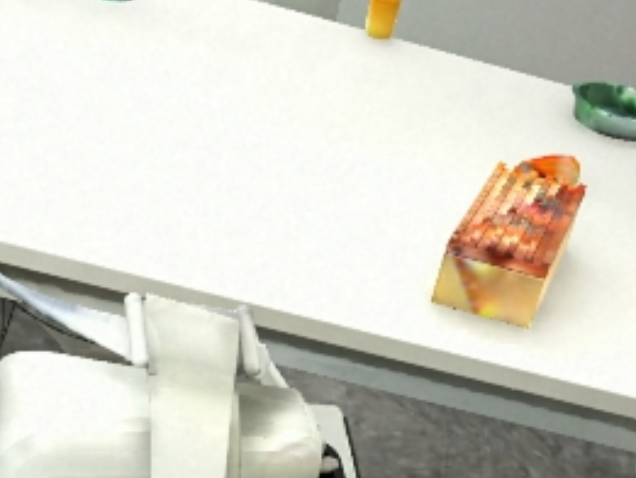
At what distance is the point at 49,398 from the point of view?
725mm

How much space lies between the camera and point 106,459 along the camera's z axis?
717 mm

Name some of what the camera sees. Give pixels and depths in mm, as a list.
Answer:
- white vr headset (49, 447): 713 mm
- rectangular block (542, 208): 1414 mm
- shallow round dish (612, 101): 1939 mm

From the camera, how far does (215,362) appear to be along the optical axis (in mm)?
721

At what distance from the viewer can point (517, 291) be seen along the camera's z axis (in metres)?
1.31

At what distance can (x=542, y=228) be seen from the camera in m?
1.36

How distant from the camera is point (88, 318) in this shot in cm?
73.7

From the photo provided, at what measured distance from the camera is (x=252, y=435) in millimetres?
732
